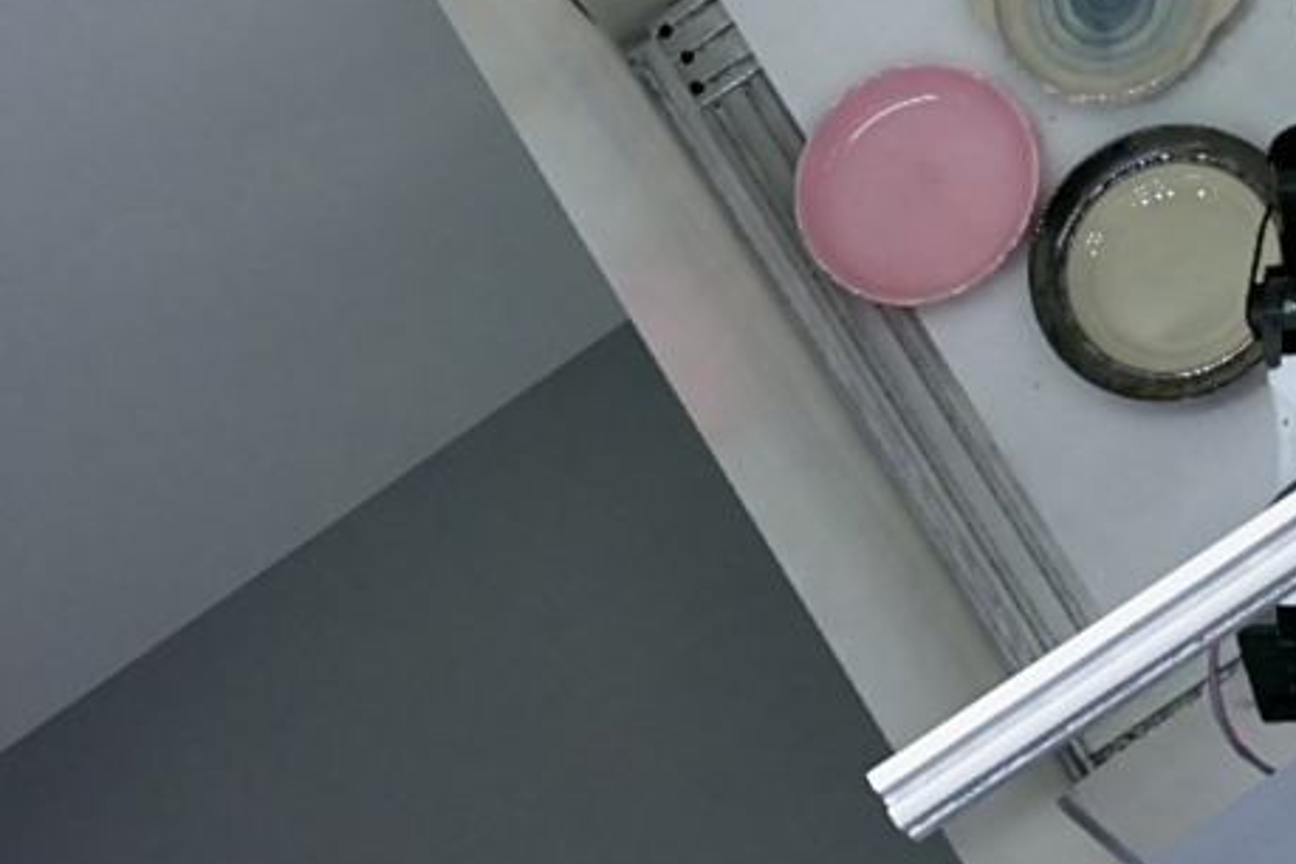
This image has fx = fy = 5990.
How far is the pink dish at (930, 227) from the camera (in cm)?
472.2
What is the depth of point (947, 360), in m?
4.691
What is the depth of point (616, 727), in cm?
549.9
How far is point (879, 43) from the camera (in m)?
4.786
